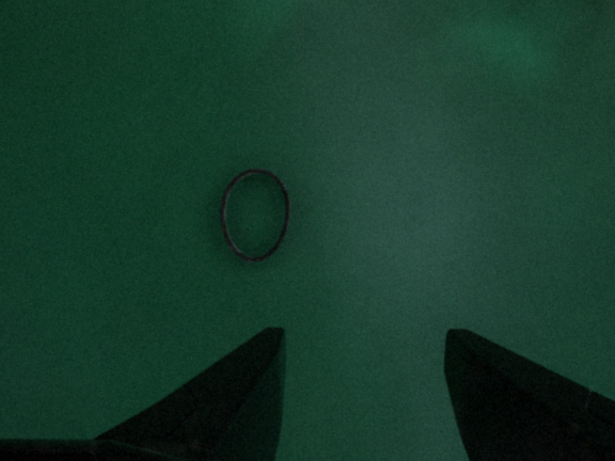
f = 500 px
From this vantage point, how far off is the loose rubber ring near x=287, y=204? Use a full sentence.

Along the camera's viewing axis, the loose rubber ring near x=287, y=204 is 0.157 m out.

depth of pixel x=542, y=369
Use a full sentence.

As far as I can tell, pixel x=542, y=369 is 0.080 m from the camera.

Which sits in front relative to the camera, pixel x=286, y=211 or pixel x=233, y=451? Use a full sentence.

Comparing pixel x=286, y=211 and pixel x=233, y=451, the smaller distance from the camera belongs to pixel x=233, y=451.

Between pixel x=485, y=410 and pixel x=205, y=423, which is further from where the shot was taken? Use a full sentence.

When pixel x=205, y=423 and pixel x=485, y=410 are compared by camera distance, the farther is pixel x=485, y=410.

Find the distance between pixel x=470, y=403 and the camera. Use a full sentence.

In camera coordinates, pixel x=470, y=403 has a depth of 0.090 m.

